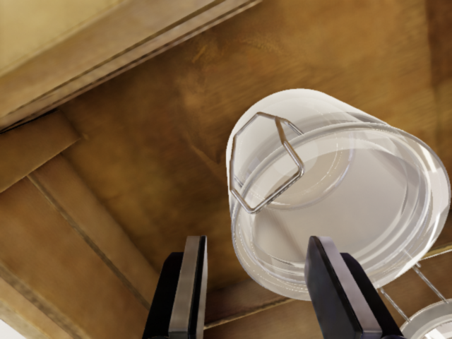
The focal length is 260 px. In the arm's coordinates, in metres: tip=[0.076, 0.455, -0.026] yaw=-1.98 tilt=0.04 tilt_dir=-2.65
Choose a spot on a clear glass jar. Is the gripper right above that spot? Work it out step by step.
Clear glass jar: at (316, 181)
Spot straight below the gripper: (252, 232)
Error right in the image ~ 0.059 m
Error up in the image ~ -0.020 m (measured in the arm's xy plane; from this camera angle, the point appears above the landing spot)
Image right, in the arm's axes = (cos(yaw), sin(yaw)) = (cos(-1.98), sin(-1.98)) = (-0.398, -0.917)
Image up, in the arm's axes = (-sin(yaw), cos(yaw)) = (0.917, -0.398)
Move = error right * image right + error up * image up = 0.059 * (-0.398, -0.917) + (-0.020) * (0.917, -0.398) = (-0.042, -0.046) m
Target = tip + move = (0.076, 0.455) + (-0.042, -0.046) = (0.034, 0.409) m
Distance to move = sqrt((-0.042)**2 + (-0.046)**2) = 0.062 m
Lined up (within 0.02 m)? 0.062 >= 0.02, so no
